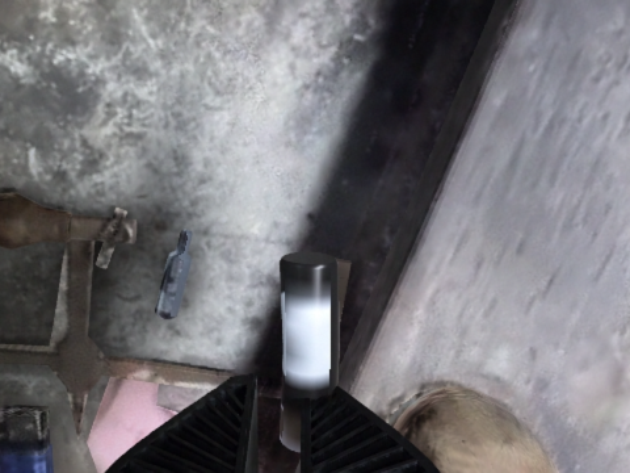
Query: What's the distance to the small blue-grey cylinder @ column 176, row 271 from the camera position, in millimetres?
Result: 308 millimetres
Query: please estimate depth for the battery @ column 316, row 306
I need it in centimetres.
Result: 14.1 centimetres
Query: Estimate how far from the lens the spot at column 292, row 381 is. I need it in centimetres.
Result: 14.6 centimetres
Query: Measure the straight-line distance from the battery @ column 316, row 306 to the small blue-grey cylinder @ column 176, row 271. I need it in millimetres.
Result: 177 millimetres
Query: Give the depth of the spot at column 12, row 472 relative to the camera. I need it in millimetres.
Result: 324 millimetres
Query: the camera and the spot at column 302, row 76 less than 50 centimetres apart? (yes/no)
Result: Yes
